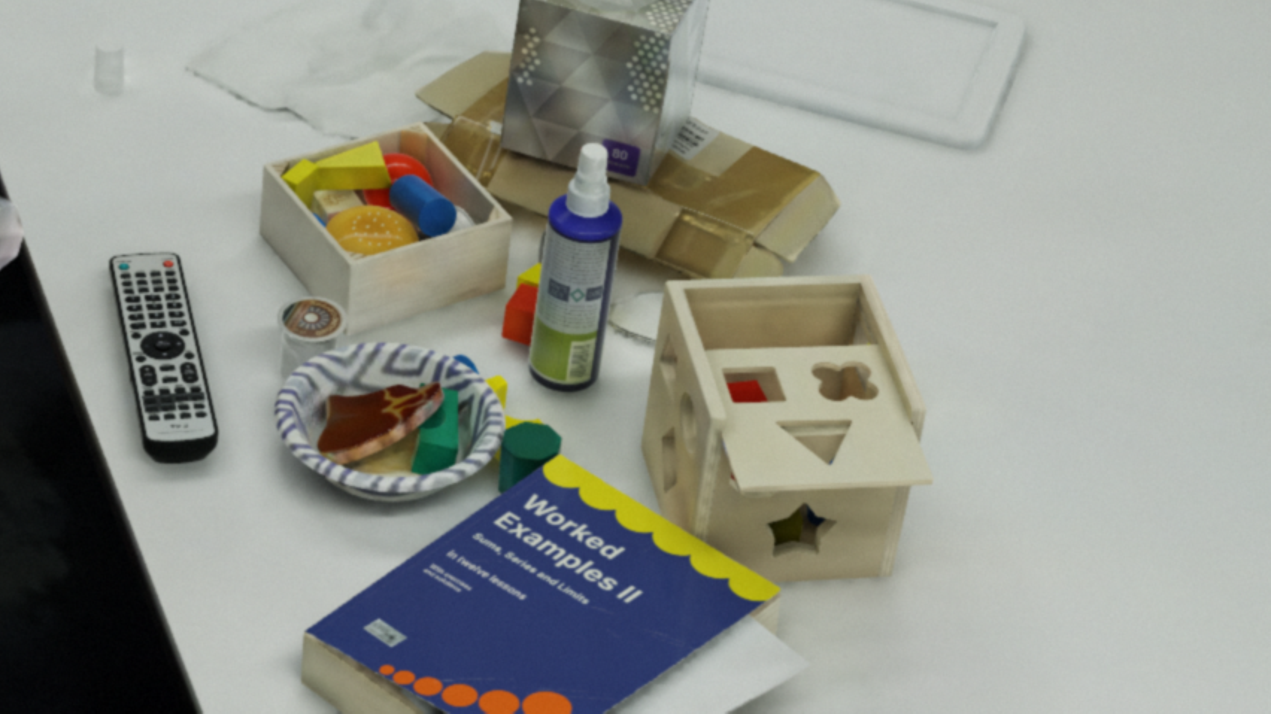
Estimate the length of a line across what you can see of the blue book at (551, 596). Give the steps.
Real span ≈ 26.0 cm
Endpoints: (323, 700), (690, 534)
Apparent span = √((690 − 323)² + (700 − 534)²) = 403 px
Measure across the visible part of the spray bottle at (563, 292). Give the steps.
Real span ≈ 4.9 cm
Endpoints: (538, 289), (610, 299)
Apparent span = √((610 − 538)² + (299 − 289)²) = 73 px
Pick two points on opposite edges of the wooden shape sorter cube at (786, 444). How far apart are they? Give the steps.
Real span ≈ 19.7 cm
Endpoints: (780, 277), (791, 581)
Apparent span = √((791 − 780)² + (581 − 277)²) = 304 px
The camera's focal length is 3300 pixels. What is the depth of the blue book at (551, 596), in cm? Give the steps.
Depth = focal length × real span / apparent span = 3300 × 26.0 / 403 = 212.9 cm
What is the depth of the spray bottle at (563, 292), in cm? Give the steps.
Depth = focal length × real span / apparent span = 3300 × 4.9 / 73 = 221.5 cm
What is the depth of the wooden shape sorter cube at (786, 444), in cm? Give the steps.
Depth = focal length × real span / apparent span = 3300 × 19.7 / 304 = 213.8 cm
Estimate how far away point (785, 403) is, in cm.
207.0
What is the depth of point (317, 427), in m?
2.202
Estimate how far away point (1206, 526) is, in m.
2.211
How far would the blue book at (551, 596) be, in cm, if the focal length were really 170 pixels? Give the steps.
Depth = focal length × real span / apparent span = 170 × 26.0 / 403 = 11.0 cm
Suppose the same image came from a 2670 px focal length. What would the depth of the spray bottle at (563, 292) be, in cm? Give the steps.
Depth = focal length × real span / apparent span = 2670 × 4.9 / 73 = 179.2 cm
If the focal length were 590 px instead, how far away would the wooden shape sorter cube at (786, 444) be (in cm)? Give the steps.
Depth = focal length × real span / apparent span = 590 × 19.7 / 304 = 38.2 cm
